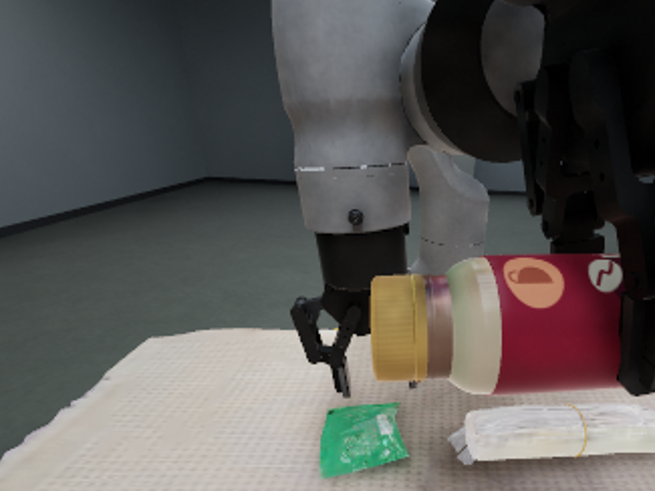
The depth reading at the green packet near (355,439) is 369 millimetres.
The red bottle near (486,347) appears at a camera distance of 106 millimetres.
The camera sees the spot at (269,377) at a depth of 524 millimetres.
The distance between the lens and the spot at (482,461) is 329 millimetres.
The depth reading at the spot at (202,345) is 625 millimetres.
